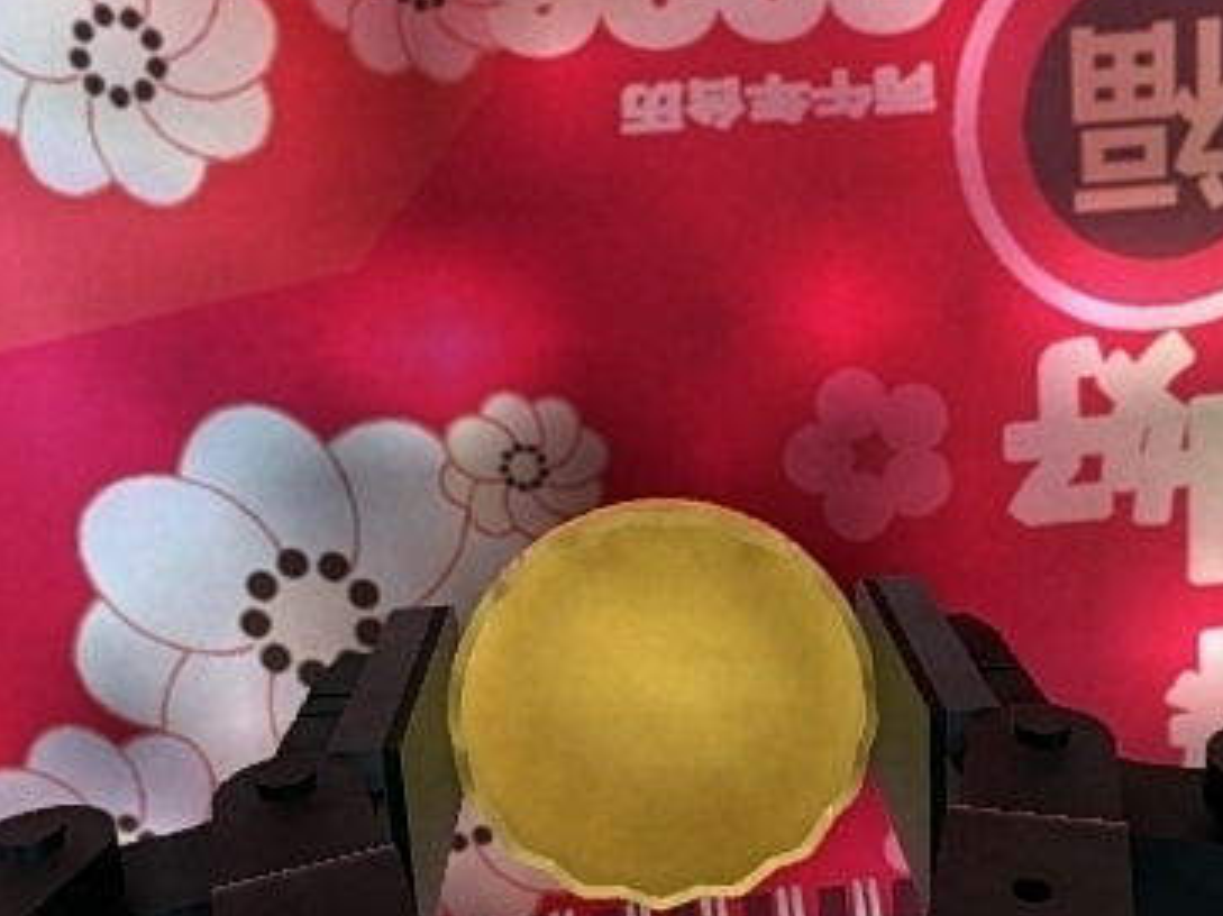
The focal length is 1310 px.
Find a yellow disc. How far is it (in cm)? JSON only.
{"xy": [746, 705], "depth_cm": 16.0}
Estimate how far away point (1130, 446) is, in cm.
16.8
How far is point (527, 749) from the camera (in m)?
0.156
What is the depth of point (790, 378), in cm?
16.4
